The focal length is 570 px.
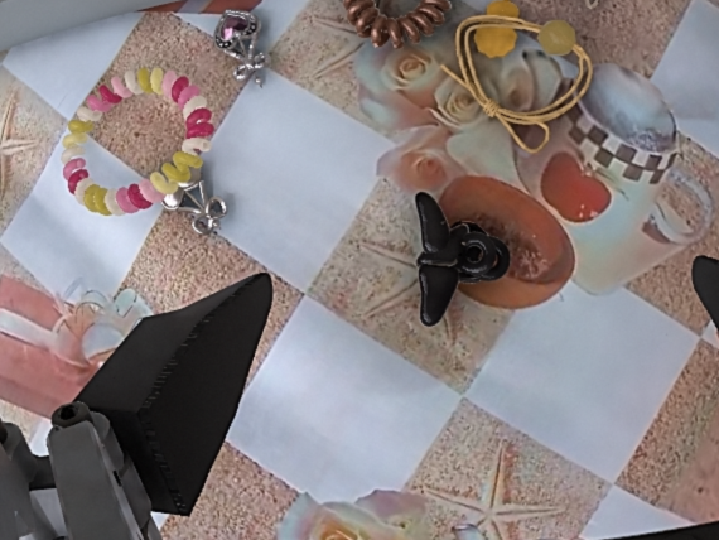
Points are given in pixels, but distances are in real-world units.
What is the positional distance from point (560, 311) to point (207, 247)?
13.4cm

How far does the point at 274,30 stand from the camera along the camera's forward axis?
0.714 ft

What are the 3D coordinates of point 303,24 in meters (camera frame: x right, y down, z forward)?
(-0.025, -0.099, 0.216)

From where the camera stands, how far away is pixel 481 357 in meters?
0.198

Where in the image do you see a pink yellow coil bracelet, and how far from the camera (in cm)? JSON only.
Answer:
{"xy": [122, 198], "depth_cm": 20.6}

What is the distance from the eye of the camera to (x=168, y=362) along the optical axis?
8.1 cm

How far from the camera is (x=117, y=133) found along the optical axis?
22.5 centimetres

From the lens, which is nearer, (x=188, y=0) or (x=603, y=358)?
(x=603, y=358)

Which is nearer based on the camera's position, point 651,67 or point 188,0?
point 651,67

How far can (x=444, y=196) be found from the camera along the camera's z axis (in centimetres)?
20.3

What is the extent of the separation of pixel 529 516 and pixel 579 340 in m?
0.069

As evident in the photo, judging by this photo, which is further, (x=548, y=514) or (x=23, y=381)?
(x=23, y=381)

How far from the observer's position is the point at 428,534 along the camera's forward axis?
0.195 meters

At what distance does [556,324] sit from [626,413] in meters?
0.044

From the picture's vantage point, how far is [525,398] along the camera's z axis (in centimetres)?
19.4

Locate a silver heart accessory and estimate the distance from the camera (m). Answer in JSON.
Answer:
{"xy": [245, 25], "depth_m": 0.213}

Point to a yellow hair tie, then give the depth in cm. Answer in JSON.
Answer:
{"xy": [505, 14], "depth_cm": 20.0}

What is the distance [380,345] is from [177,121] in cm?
12.3

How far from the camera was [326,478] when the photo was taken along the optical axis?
0.655 feet

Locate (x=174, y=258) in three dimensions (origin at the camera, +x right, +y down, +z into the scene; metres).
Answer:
(-0.073, -0.004, 0.217)
